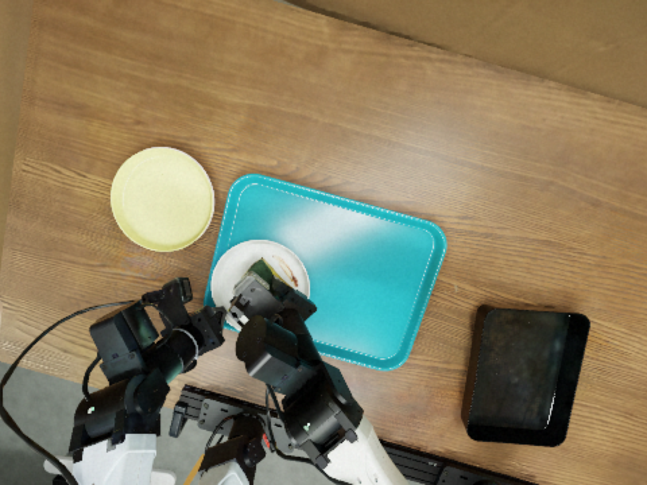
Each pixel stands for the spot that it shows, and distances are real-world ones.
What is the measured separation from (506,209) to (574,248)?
14.9 cm

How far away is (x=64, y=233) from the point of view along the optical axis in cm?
57.0

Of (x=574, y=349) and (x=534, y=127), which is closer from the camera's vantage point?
(x=534, y=127)

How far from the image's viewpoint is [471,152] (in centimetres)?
57.6

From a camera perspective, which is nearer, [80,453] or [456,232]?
[80,453]

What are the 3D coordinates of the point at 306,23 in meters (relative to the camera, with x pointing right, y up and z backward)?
(-0.031, 0.374, -0.531)

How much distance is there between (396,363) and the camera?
61.8 centimetres

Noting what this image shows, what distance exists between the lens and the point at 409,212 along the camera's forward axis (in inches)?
23.18

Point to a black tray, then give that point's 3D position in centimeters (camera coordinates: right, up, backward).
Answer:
(534,408), at (41.4, -33.0, -65.2)

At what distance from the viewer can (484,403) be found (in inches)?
25.47

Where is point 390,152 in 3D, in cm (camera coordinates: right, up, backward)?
(11.7, 16.1, -57.1)

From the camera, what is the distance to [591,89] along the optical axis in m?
0.562

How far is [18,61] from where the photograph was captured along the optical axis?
0.517 metres

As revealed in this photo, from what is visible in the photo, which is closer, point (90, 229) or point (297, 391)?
point (297, 391)

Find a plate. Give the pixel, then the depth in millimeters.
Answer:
(170, 186), 555 millimeters

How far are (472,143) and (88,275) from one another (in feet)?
2.514

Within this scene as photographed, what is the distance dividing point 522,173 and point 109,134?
2.462 feet

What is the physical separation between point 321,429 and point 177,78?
23.31 inches

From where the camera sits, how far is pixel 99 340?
36.4 cm
